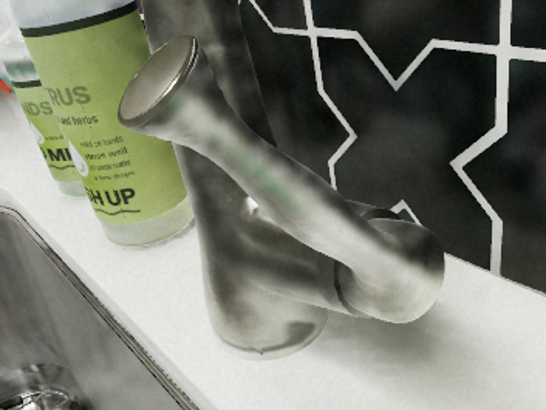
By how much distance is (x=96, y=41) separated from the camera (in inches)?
10.71

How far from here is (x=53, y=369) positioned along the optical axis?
54.9cm

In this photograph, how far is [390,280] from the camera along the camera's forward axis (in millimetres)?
144

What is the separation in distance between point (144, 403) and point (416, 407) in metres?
0.17

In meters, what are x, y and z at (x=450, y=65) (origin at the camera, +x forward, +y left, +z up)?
(0.222, -0.072, 0.056)

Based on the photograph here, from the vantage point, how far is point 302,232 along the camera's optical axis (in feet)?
0.35

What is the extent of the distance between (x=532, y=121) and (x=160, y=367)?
20.2 centimetres

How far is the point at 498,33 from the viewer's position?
200mm

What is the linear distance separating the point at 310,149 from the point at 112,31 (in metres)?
0.13

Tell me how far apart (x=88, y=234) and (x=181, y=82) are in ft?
1.00

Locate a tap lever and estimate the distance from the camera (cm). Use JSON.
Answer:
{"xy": [382, 277], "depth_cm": 14.1}

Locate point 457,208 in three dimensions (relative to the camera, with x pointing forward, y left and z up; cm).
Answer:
(25.3, -8.6, -0.2)

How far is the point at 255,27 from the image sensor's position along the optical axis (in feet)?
1.03

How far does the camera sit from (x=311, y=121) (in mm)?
312

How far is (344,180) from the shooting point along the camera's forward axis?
31.2cm
